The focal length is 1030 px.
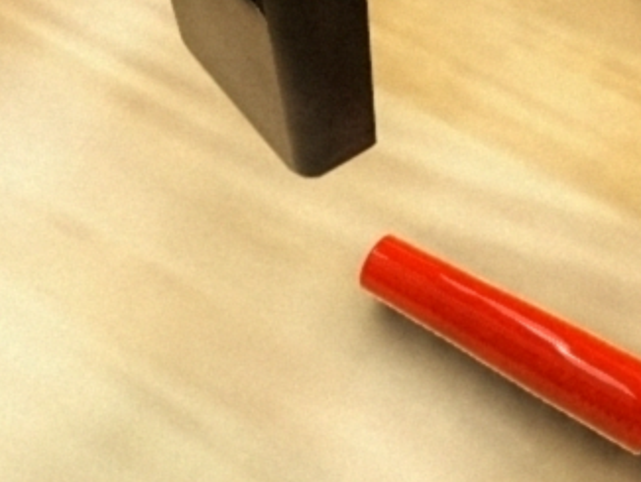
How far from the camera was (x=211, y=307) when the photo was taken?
0.13m

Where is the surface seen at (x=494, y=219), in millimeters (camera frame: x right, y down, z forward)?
(24, -3, 138)

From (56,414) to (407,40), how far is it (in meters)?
0.07

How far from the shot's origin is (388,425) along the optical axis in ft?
0.40

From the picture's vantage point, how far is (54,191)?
0.14 m

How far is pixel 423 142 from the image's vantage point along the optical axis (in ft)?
0.48

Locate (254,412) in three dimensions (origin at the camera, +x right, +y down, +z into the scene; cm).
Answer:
(-0.7, 2.0, 12.4)

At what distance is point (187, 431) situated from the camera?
123mm

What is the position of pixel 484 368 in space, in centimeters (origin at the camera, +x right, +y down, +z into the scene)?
(2.0, 1.6, 12.6)

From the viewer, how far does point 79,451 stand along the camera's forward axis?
0.12 m

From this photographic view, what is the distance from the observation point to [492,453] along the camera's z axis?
0.392 ft

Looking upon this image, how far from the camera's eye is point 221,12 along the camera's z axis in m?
0.08

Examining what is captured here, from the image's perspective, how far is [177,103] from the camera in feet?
0.49

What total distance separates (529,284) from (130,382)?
0.167 feet
